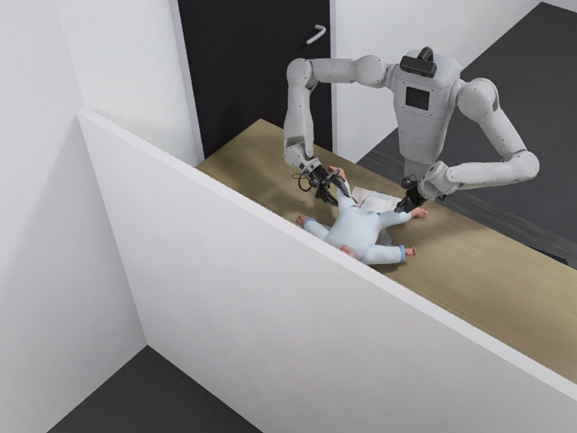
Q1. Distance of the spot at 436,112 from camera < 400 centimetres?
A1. Yes.

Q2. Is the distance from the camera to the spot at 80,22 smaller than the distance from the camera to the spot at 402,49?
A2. Yes.

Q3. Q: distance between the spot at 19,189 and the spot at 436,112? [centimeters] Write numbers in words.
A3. One hundred forty-six centimetres.

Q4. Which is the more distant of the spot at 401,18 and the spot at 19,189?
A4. The spot at 401,18.

